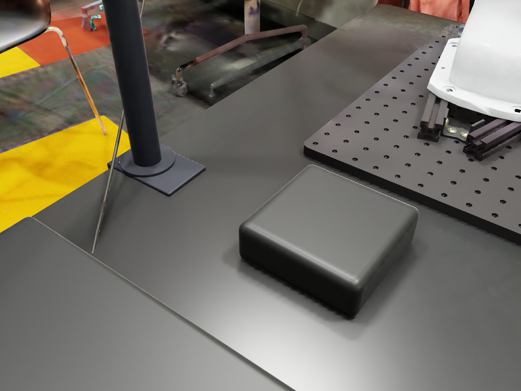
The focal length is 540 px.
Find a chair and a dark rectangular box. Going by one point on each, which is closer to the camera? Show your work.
Chair: pixel (13, 32), depth ≈ 173.9 cm
Dark rectangular box: pixel (335, 222), depth ≈ 46.3 cm
Comparison: 46.3 < 173.9
Answer: dark rectangular box
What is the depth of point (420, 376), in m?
0.398
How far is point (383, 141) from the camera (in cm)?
61.6
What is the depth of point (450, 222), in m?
0.529
